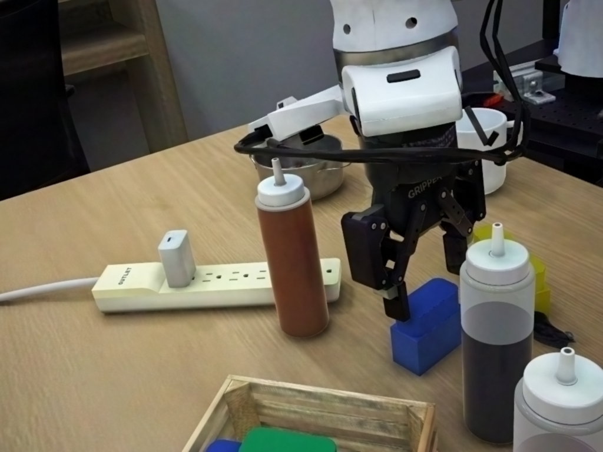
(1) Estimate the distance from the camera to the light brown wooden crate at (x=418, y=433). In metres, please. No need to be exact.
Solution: 0.46 m
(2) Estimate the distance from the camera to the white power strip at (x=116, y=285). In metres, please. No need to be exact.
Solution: 0.70 m
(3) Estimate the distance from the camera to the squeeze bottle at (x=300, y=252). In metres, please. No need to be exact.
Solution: 0.58 m
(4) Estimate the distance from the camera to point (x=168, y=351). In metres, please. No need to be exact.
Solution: 0.64 m
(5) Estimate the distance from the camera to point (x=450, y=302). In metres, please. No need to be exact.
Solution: 0.57 m
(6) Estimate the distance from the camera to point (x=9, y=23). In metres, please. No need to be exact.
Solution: 1.52 m
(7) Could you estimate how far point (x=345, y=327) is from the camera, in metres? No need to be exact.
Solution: 0.64 m
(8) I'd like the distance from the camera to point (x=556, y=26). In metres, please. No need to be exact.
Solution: 1.34 m
